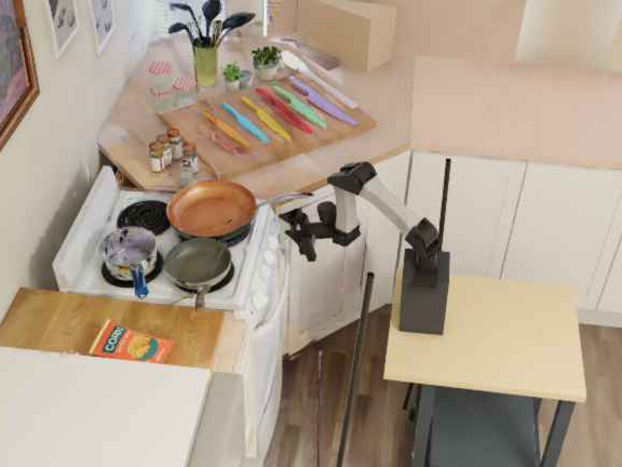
**For this photo, is point (469, 431) or the green crock at (206, 43) closer to the camera?**
point (469, 431)

**Can you tell if the bushy plant at (264, 63) is more than 5.3 ft away from the camera? (Y/N)**
Y

**Need to know the nearer one: the grey frying pan at (190, 266) or the green kitchen knife at (312, 117).**
the grey frying pan

**Figure out whether the saucepan at (131, 259) or point (570, 116) is nearer the camera.**
the saucepan at (131, 259)

